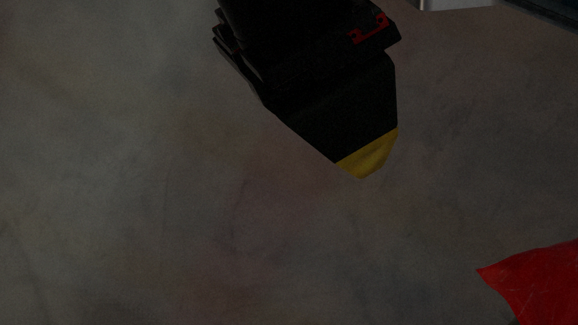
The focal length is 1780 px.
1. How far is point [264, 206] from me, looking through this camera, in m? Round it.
1.2 metres.
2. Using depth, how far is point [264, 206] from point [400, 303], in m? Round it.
0.1 metres.
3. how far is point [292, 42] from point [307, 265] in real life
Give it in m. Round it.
0.4 metres.
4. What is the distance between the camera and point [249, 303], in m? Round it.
1.2 metres.
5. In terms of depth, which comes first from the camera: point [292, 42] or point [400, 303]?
Point [292, 42].
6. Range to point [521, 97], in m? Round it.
1.3 metres.
